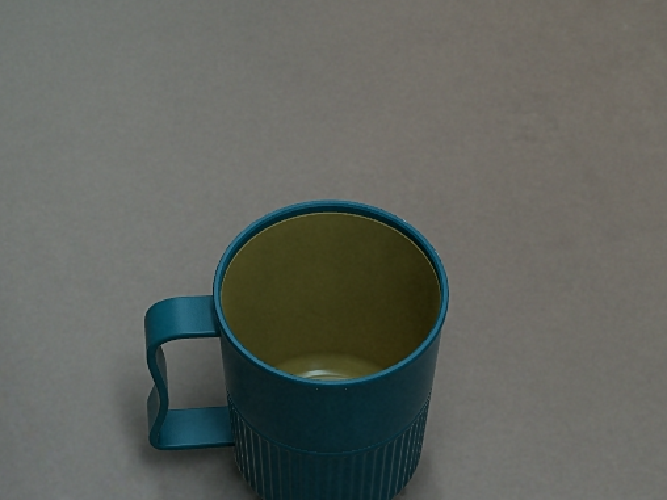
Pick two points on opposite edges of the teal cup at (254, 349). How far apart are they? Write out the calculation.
Physical size ≈ 10.5 cm
Edge pixels: (145, 349), (438, 349)
Apparent size = 438 - 145 = 293 px
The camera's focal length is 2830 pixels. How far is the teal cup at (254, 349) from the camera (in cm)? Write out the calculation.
Depth = focal length · physical size / apparent size = 2830 · 10.5 / 293 = 101.4 cm
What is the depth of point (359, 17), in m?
1.240
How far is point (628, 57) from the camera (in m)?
1.233
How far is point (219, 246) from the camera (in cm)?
115.1
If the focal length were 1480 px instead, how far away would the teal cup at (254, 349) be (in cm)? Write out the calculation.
Depth = focal length · physical size / apparent size = 1480 · 10.5 / 293 = 53.0 cm
